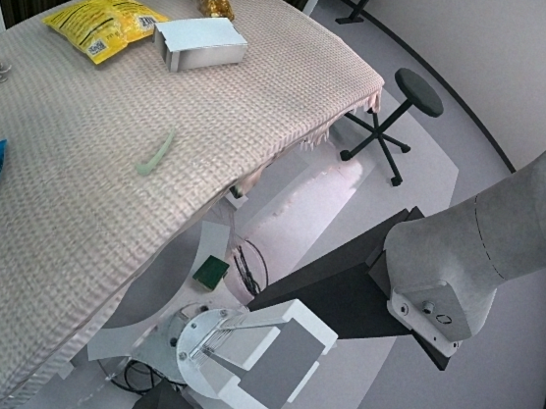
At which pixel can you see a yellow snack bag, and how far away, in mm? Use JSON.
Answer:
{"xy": [102, 35], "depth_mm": 308}

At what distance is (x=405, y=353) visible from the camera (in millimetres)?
1052

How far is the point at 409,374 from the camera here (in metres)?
1.01

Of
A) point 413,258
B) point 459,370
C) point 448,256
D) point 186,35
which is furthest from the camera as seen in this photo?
point 459,370

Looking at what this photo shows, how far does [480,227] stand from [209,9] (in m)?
0.57

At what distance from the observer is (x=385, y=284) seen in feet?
1.04

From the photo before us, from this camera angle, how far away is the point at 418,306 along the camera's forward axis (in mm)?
306

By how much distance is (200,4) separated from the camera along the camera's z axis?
0.45 m

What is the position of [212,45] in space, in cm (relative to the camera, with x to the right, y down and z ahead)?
(-9.1, -23.7, 35.8)

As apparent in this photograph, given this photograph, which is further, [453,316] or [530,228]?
[453,316]

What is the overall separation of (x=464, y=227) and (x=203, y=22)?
47.8cm

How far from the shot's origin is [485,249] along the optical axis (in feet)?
0.71

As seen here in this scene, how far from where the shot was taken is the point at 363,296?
37.1 centimetres

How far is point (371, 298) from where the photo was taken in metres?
0.36

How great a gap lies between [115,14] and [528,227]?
59.3 centimetres

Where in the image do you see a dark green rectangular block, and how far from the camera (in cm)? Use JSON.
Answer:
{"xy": [203, 275], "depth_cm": 79.3}

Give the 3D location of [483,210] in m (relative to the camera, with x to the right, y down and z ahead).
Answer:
(0.215, 0.000, 0.225)

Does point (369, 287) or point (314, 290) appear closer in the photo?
point (369, 287)

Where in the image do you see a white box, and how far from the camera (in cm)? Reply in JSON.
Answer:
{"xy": [220, 38], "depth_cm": 37.2}

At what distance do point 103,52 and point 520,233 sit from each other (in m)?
0.55

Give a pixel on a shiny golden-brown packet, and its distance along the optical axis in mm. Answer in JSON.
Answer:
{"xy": [221, 7], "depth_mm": 445}
